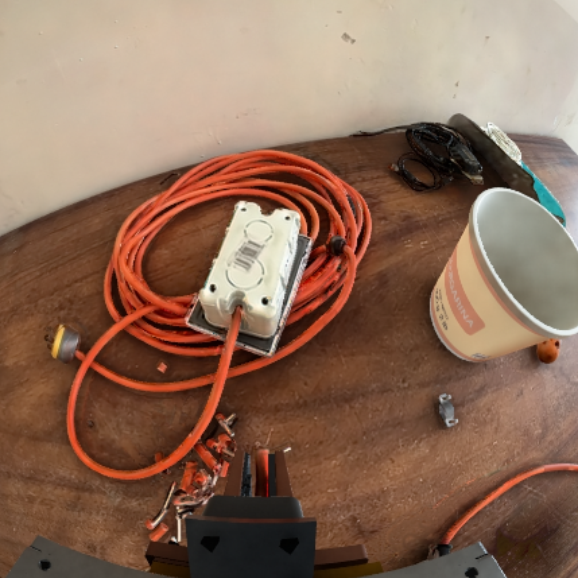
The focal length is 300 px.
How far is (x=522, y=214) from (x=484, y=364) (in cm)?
15.0

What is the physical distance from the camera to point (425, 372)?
0.253 meters

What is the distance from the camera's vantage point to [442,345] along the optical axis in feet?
0.870

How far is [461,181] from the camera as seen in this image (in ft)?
1.260

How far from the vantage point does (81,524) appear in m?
0.167

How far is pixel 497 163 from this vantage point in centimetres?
34.6

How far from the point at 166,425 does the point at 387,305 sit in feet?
0.763

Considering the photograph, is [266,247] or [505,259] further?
[505,259]

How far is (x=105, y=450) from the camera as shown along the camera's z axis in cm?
20.6

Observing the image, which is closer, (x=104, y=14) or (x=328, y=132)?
(x=104, y=14)

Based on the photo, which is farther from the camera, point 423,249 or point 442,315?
point 423,249

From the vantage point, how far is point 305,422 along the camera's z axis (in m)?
0.232

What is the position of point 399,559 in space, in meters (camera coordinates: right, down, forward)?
(0.100, 0.230, 0.170)

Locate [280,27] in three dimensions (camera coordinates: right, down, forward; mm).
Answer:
(-3, -304, 256)

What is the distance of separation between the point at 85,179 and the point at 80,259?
0.406 feet

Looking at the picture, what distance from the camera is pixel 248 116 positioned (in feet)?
1.140

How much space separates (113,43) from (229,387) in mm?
378
